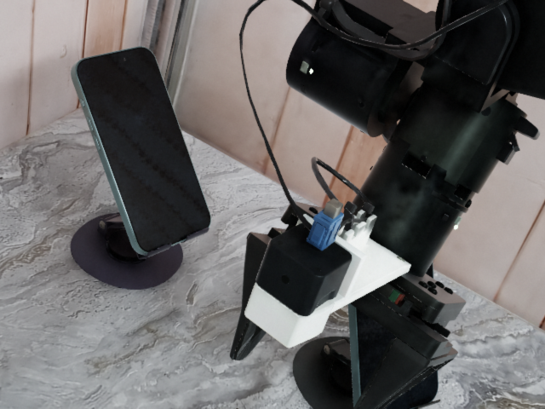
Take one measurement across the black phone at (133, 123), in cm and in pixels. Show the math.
Actual size ≈ 14.7 cm
Edges: (108, 52), (176, 244)
Size in pixels = √((176 - 108)² + (244 - 52)²) = 204 px
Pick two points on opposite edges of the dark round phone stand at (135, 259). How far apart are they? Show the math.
Actual size ≈ 8.5 cm
Edges: (77, 230), (170, 277)
Size in pixels = √((170 - 77)² + (277 - 230)²) = 104 px
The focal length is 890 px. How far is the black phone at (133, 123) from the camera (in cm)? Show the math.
Distance from the camera = focal length · actual size / size in pixels = 890 · 14.7 / 204 = 64.1 cm
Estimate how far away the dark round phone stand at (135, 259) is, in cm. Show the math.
Distance from the camera = focal length · actual size / size in pixels = 890 · 8.5 / 104 = 72.7 cm
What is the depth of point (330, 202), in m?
0.401
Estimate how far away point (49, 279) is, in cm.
65.6
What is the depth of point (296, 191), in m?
0.911
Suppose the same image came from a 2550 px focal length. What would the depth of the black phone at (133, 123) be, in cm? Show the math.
Distance from the camera = focal length · actual size / size in pixels = 2550 · 14.7 / 204 = 183.8 cm
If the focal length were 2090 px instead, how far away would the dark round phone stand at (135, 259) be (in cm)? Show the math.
Distance from the camera = focal length · actual size / size in pixels = 2090 · 8.5 / 104 = 170.8 cm
